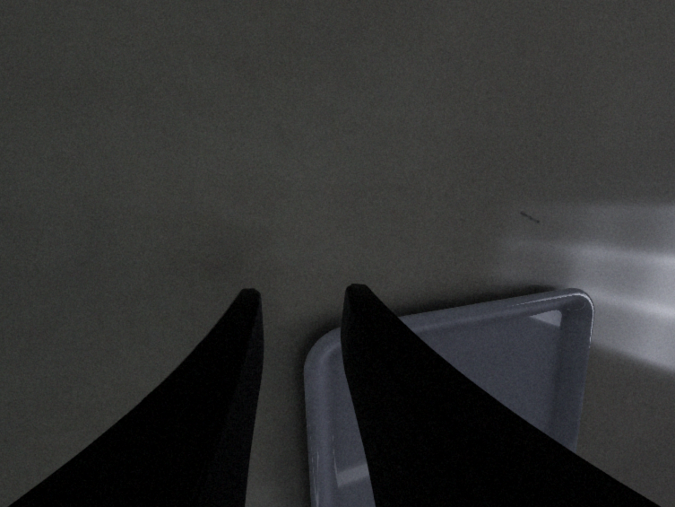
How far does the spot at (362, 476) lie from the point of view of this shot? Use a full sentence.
Looking through the camera, the spot at (362, 476) is about 22.2 centimetres away.
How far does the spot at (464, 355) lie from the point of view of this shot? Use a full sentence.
Looking through the camera, the spot at (464, 355) is about 24.5 centimetres away.
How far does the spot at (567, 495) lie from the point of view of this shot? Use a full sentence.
Looking through the camera, the spot at (567, 495) is about 3.2 centimetres away.
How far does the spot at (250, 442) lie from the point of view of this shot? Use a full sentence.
Looking through the camera, the spot at (250, 442) is about 6.0 centimetres away.
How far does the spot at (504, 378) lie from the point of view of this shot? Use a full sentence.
Looking through the camera, the spot at (504, 378) is about 26.6 centimetres away.
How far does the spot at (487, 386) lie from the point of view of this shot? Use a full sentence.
Looking through the camera, the spot at (487, 386) is about 26.0 centimetres away.
